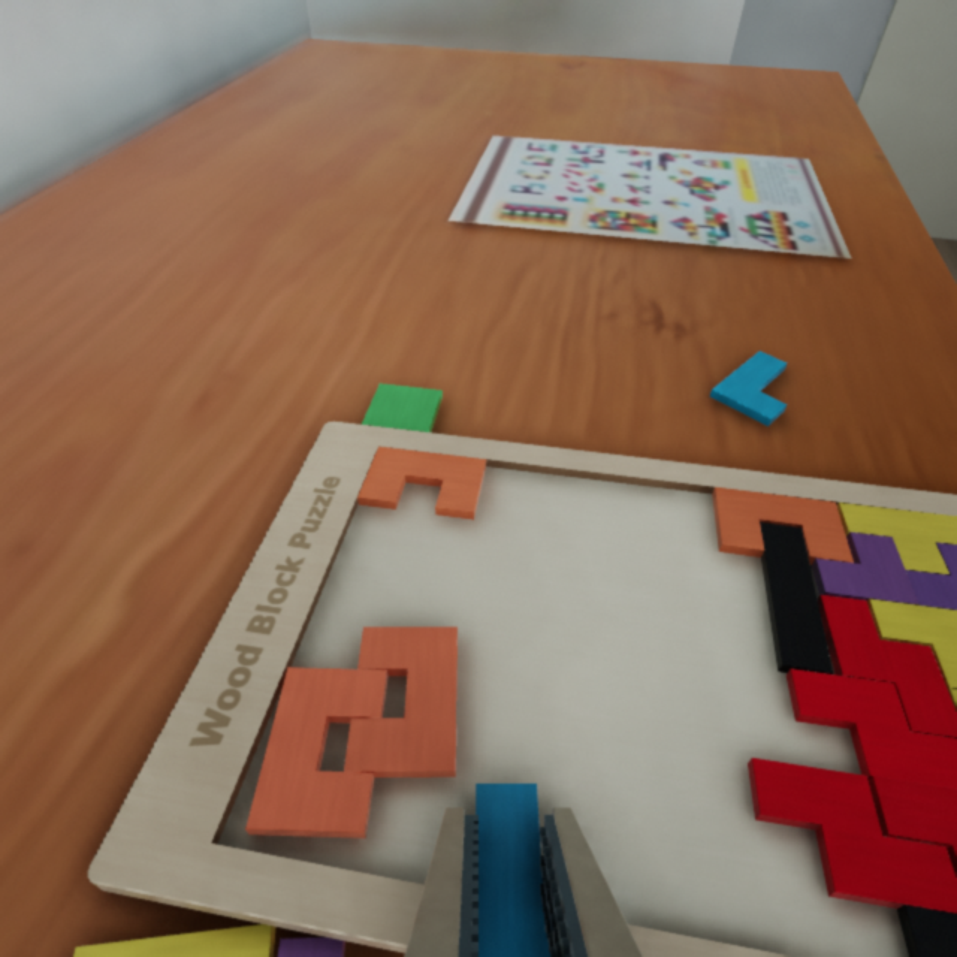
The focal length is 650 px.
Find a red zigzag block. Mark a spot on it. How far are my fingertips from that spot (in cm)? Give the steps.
Where the fingertips would meet: pixel (509, 862), depth ≈ 14.1 cm
Red zigzag block: pixel (853, 875), depth ≈ 15.6 cm
Forward = object depth − fingertip depth = 15.6 − 14.1 = 1.5 cm
Right of the fingertips ≈ 8.4 cm
Down from the fingertips ≈ 1.2 cm
Total distance = √(forward² + right² + down²) = √(1.5² + 8.4² + 1.2²) = 8.6 cm
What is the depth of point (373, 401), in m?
0.292
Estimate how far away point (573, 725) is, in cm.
18.7
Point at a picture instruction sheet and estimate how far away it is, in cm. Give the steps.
Pixel: (495, 187)
Edge pixels: (472, 175), (829, 208)
Span in pixels = √((829 − 472)² + (208 − 175)²) = 359 px
Physical span ≈ 25.2 cm
Depth = focal length × physical span / span in pixels = 650 × 25.2 / 359 = 45.6 cm
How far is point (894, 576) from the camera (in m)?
0.222
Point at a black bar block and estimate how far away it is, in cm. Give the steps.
Pixel: (791, 598)
Edge pixels: (767, 603), (816, 594)
Span in pixels = √((816 − 767)² + (603 − 594)²) = 50 px
Physical span ≈ 1.7 cm
Depth = focal length × physical span / span in pixels = 650 × 1.7 / 50 = 22.1 cm
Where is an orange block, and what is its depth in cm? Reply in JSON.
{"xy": [398, 648], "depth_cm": 19.9}
